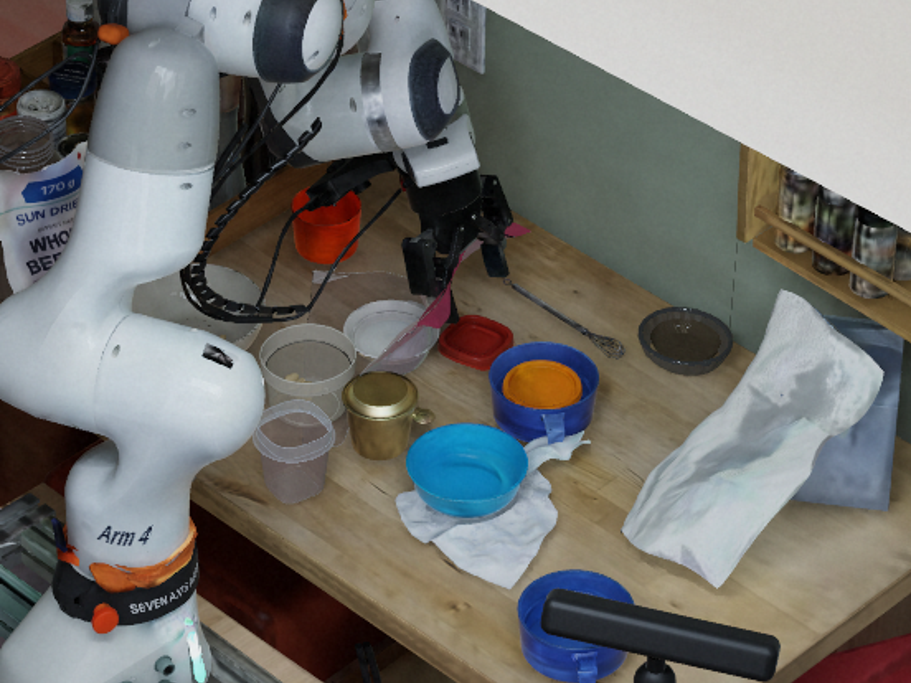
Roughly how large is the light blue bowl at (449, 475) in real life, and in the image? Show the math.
True size ≈ 11.4 cm
Edge pixels: (408, 470), (527, 470)
Size in the image = 527 − 408 = 119 px
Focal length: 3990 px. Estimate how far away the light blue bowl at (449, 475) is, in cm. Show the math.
Distance from the camera = focal length × true size ÷ size in the image = 3990 × 11.4 ÷ 119 = 382.2 cm
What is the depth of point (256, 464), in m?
3.846
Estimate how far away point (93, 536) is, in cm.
346.2
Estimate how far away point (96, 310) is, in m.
3.359
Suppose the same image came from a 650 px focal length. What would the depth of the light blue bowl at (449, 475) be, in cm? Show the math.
Distance from the camera = focal length × true size ÷ size in the image = 650 × 11.4 ÷ 119 = 62.3 cm
